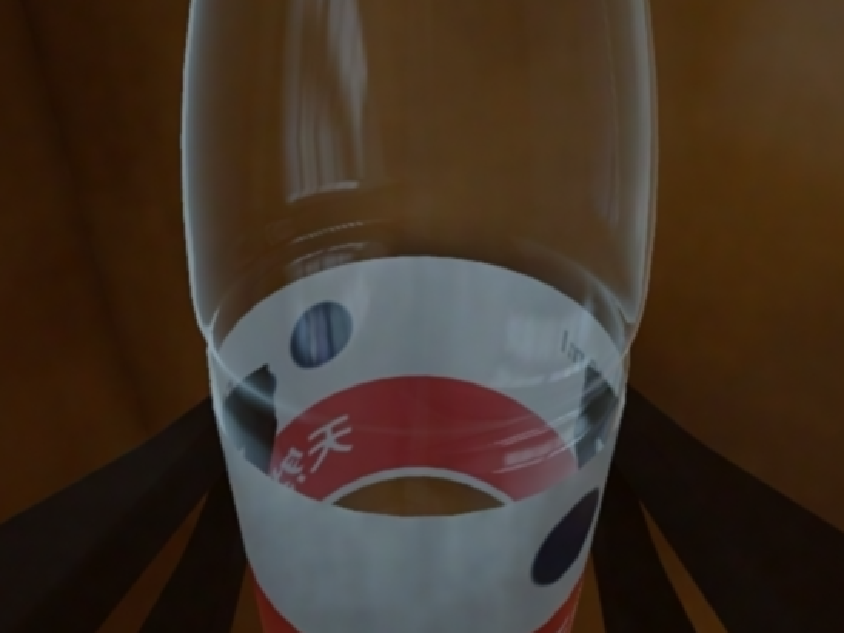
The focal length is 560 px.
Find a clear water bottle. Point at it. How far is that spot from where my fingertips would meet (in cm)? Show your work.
Where the fingertips would meet: pixel (423, 383), depth ~ 11.3 cm
Clear water bottle: pixel (399, 230), depth ~ 4.9 cm
Forward = object depth - fingertip depth = 4.9 - 11.3 = -6.4 cm
Right of the fingertips ~ -0.2 cm
Down from the fingertips ~ -2.6 cm
Distance = sqrt(forward**2 + right**2 + down**2) = sqrt((-6.4)**2 + (-0.2)**2 + (-2.6)**2) = 6.9 cm
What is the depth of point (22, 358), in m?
0.16
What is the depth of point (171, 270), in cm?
16.5
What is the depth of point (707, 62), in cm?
9.1
